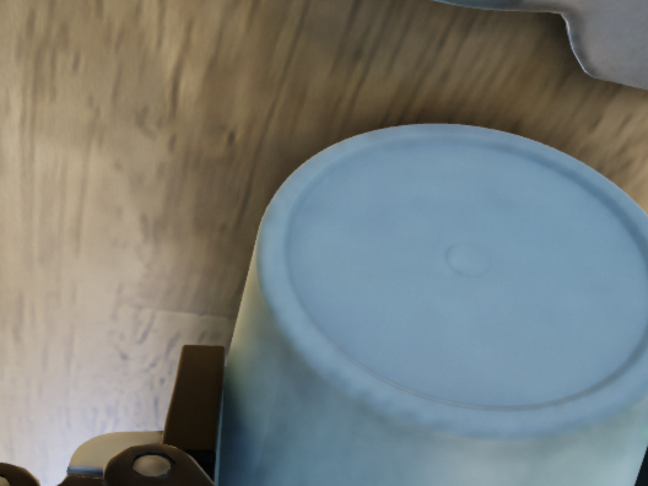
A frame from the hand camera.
What's the camera depth reading for the point at (535, 360) in m? Roughly is fine.
Answer:
0.12 m
Judging from the image, how far is the point at (462, 115) from the point at (624, 220) in m? Roughly is fine.
Answer:
0.03 m
I'd like the distance from the camera to the point at (371, 412). Measure in m. Roughly is fine.
Answer:
0.12 m
The point at (462, 115) is less than 0.3 m from camera, true? Yes or no?
Answer:
Yes
Which is at less depth: the point at (496, 296) or the point at (5, 314)?
Answer:
The point at (496, 296)
I need to know: is the point at (465, 39) over 0.3 m from the camera? Yes or no?
Answer:
No
